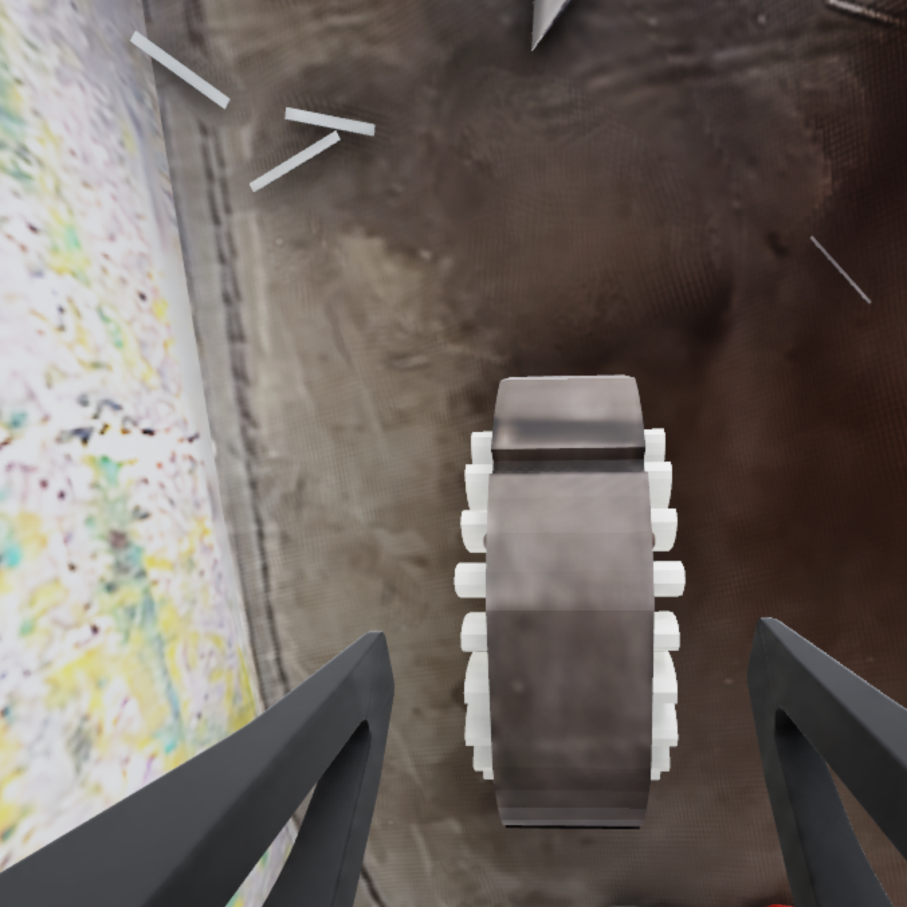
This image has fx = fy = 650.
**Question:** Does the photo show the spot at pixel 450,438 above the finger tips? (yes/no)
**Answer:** Yes.

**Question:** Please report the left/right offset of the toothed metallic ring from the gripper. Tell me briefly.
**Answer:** That's 4 millimetres left.

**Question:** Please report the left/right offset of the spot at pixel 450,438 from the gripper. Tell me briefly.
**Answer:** That's 35 millimetres left.

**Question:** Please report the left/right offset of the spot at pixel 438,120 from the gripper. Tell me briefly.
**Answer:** That's 36 millimetres left.

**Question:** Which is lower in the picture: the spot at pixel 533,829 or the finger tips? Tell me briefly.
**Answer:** The spot at pixel 533,829 is lower in the picture.

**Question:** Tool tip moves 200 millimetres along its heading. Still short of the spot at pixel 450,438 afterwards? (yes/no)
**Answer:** No

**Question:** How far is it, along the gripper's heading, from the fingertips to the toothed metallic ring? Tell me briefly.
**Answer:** That'd be 6 millimetres.

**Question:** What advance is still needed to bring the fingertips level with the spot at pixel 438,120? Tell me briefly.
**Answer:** That'd be 122 millimetres.

